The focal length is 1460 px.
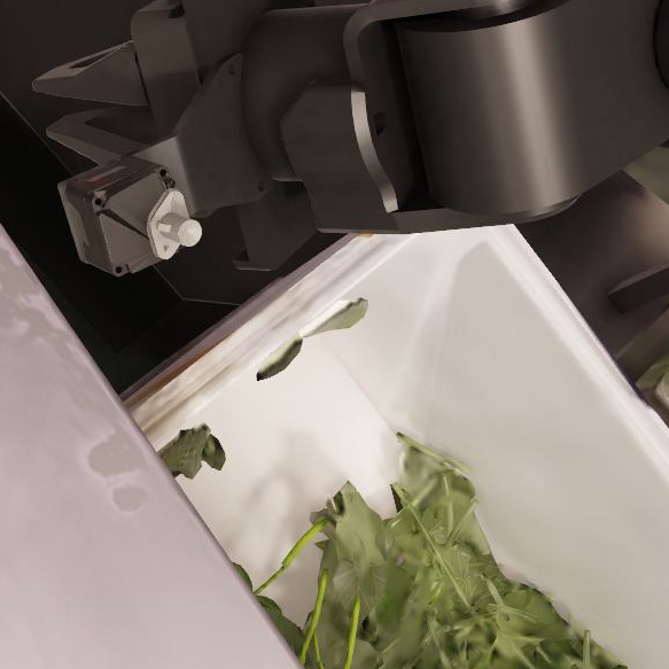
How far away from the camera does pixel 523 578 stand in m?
1.244

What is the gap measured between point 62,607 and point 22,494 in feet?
0.169

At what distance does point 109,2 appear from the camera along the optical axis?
1362 mm

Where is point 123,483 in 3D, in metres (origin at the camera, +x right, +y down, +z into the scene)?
(-0.095, 0.066, 0.664)

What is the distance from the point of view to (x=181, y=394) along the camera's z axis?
89.0 centimetres

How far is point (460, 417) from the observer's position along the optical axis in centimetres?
116.9

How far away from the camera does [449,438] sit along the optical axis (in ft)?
3.937

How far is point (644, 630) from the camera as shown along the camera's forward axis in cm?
115.7

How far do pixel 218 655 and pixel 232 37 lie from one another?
12.50 inches

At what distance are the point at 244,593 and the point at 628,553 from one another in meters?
0.510

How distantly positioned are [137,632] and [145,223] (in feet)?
0.974

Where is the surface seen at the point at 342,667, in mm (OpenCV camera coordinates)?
(6, 247, 1120)

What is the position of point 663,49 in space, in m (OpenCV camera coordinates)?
(0.099, -0.085, 0.430)

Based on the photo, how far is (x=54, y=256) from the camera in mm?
1446

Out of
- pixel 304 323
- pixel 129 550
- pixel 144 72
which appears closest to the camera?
pixel 144 72

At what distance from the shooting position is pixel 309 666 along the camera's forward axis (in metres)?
1.123

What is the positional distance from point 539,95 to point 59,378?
0.325 meters

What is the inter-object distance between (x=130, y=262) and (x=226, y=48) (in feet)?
0.281

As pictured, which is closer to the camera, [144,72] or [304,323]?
[144,72]

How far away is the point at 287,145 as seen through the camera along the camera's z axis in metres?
0.443

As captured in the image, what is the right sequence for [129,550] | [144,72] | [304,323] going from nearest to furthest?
[144,72]
[129,550]
[304,323]
